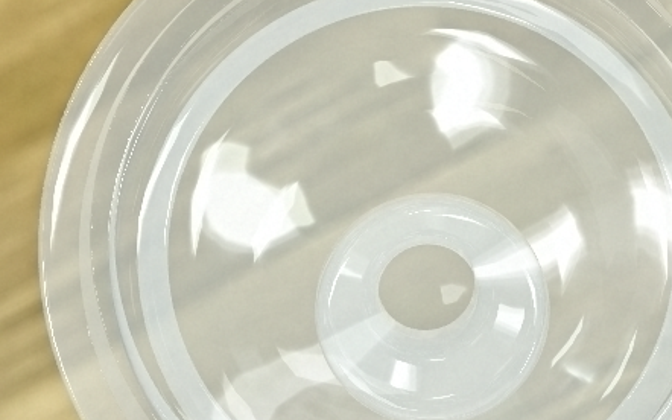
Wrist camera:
The real-world distance between the point at x=19, y=136 and the clear round plastic lid at x=316, y=236 is approximately 4.4 cm.
From where the picture was taken, the clear round plastic lid at x=316, y=236 is about 21.3 cm away.
Straight-line distance, the point at x=34, y=79 to the point at x=29, y=241: 2.1 cm.
Along the camera's viewing axis, the point at x=19, y=136 is 23.1 cm out.
By my estimate, the point at x=60, y=390 is 23.7 cm from the camera.
